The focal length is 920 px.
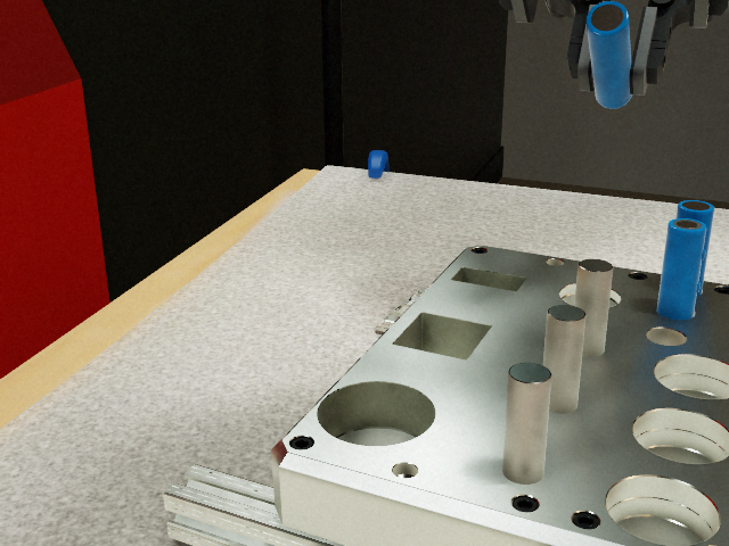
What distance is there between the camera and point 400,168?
86.56 inches

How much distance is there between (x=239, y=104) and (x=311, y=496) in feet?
3.724

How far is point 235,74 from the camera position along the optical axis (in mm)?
1402

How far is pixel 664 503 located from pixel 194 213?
1077 mm

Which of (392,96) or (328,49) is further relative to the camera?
(392,96)

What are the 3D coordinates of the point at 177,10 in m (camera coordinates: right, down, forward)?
(-0.251, -0.352, 1.233)

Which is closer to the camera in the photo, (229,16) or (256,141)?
(229,16)

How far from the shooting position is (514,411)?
13.13 inches

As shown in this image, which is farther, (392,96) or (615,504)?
(392,96)

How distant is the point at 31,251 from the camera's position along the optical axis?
3.384ft

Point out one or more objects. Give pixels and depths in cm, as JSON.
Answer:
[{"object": "blue clamp", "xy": [376, 171], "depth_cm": 86.7}]

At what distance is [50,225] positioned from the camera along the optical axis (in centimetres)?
105.5

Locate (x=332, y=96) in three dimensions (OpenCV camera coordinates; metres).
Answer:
(-0.046, -0.249, 1.294)

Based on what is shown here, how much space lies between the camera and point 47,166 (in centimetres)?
103.5

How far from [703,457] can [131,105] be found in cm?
94.1

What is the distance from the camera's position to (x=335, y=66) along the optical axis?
50.29 inches

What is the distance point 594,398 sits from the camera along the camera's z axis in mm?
398

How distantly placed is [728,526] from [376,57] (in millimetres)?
1716
